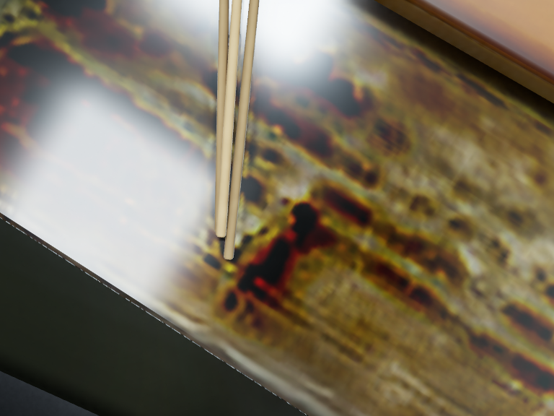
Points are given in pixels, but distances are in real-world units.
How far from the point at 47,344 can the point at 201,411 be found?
0.182 meters

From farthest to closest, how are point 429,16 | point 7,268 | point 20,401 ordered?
point 7,268 > point 20,401 > point 429,16

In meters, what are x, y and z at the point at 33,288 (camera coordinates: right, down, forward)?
(-0.263, 0.087, 0.920)

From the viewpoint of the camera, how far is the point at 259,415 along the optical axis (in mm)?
928

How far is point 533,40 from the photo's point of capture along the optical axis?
175 millimetres

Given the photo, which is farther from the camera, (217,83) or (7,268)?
(7,268)

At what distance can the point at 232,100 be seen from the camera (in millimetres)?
191

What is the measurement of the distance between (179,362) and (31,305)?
17.2 centimetres

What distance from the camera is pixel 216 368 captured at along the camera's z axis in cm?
92.5

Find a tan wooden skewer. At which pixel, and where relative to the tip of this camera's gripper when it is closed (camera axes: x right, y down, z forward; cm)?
[221, 224], offset (-1.5, 0.4, 12.0)

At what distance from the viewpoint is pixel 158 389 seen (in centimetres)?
92.7

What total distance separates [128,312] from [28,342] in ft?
0.373

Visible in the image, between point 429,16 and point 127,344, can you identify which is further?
point 127,344

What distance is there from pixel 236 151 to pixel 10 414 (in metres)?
0.676

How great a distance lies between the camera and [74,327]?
0.923 m

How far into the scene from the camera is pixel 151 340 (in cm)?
92.3

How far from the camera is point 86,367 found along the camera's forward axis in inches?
36.43

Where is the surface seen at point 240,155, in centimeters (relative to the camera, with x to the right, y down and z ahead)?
(-0.8, -1.2, 19.4)
